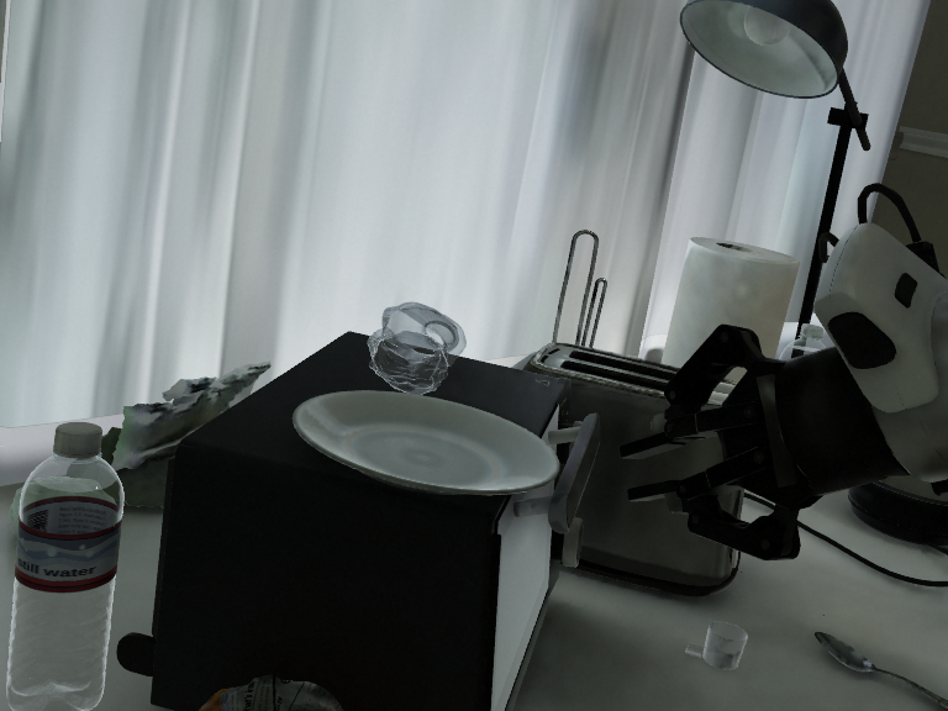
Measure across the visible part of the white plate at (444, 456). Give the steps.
Real span ≈ 17.0 cm
Opposite edges: (292, 422), (560, 466)
Span in pixels = √((560 - 292)² + (466 - 422)²) = 272 px
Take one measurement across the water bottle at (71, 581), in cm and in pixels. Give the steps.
Real span ≈ 6.1 cm
Opposite edges: (15, 578), (114, 585)
Span in pixels = √((114 - 15)² + (585 - 578)²) = 99 px
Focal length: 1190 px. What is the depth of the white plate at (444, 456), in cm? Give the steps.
Distance = focal length × real span / span in pixels = 1190 × 17.0 / 272 = 74.4 cm
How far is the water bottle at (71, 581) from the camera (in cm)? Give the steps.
Distance = focal length × real span / span in pixels = 1190 × 6.1 / 99 = 73.3 cm
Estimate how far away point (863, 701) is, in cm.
99.6
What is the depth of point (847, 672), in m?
1.042
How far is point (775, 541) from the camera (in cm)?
63.6
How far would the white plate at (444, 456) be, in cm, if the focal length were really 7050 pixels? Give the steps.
Distance = focal length × real span / span in pixels = 7050 × 17.0 / 272 = 440.6 cm
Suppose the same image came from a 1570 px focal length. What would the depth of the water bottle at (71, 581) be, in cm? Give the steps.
Distance = focal length × real span / span in pixels = 1570 × 6.1 / 99 = 96.7 cm
